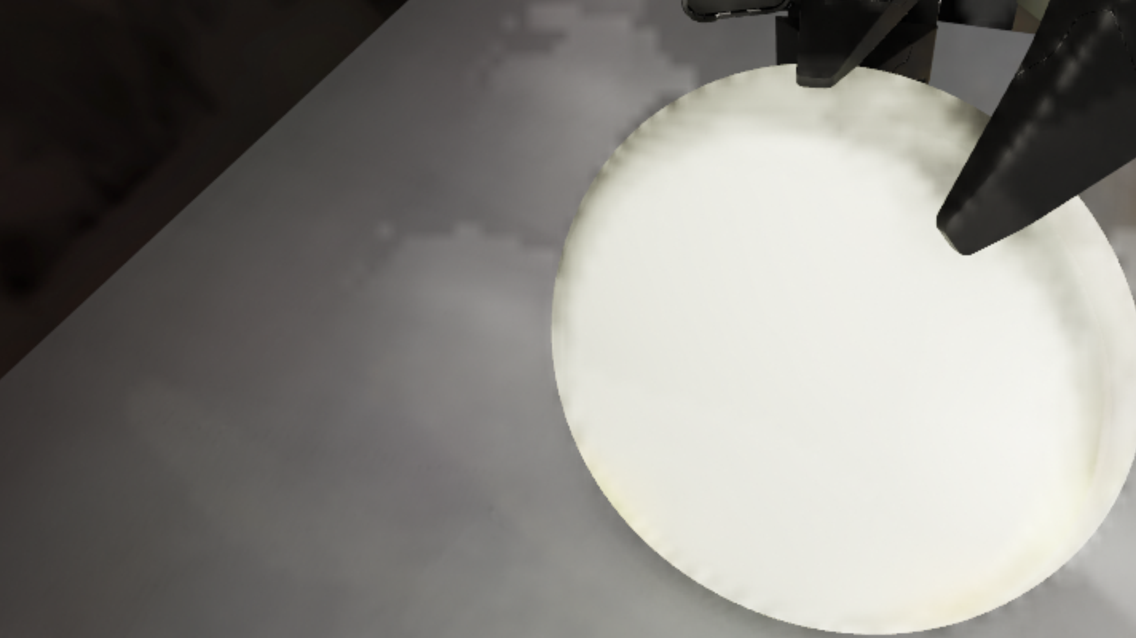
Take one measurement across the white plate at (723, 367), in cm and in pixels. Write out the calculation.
True size ≈ 17.9 cm
Edges: (617, 147), (1068, 558)
Apparent size = √((1068 − 617)² + (558 − 147)²) = 610 px
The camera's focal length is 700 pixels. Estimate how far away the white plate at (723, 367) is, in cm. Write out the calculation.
Distance from the camera = focal length × true size / apparent size = 700 × 17.9 / 610 = 20.5 cm
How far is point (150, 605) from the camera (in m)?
0.30
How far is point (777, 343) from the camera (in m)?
0.21
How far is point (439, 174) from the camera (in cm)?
44.3
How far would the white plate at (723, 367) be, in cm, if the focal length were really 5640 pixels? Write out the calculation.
Distance from the camera = focal length × true size / apparent size = 5640 × 17.9 / 610 = 165.5 cm
